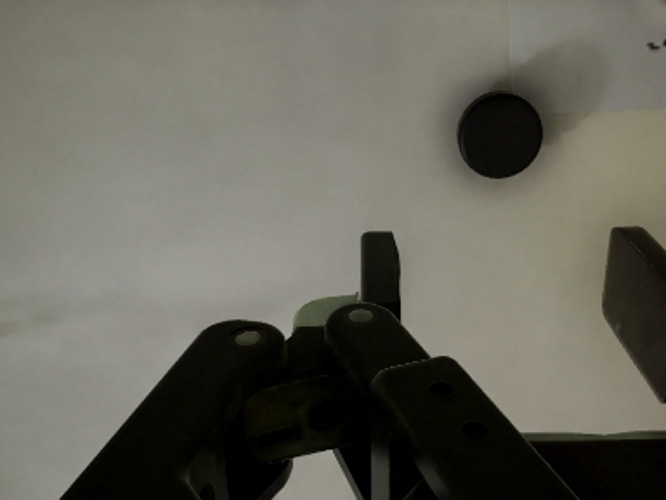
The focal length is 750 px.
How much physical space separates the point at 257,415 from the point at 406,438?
0.106 feet

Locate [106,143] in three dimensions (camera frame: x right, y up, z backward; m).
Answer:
(-0.060, 0.028, -0.199)

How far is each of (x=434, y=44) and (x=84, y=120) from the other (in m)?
0.093

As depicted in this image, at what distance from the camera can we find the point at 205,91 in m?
0.193

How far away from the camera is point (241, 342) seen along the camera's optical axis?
115mm

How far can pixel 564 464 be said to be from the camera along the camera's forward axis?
92mm

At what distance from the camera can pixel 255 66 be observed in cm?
19.0

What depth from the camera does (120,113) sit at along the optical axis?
0.642 feet

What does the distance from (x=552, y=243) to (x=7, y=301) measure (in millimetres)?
157

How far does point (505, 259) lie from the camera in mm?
211

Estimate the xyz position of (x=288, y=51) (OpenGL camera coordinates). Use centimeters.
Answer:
(-1.1, 5.0, -18.8)

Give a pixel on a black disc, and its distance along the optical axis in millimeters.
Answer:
[495,124], 187 millimeters

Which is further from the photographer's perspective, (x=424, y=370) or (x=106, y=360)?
(x=106, y=360)

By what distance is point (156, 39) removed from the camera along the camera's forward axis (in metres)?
0.188

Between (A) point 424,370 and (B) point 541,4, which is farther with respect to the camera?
(B) point 541,4

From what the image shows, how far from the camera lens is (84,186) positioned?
20.4 centimetres

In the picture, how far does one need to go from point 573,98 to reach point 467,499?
0.456 ft

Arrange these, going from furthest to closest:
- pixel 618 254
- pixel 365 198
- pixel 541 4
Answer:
pixel 365 198, pixel 541 4, pixel 618 254
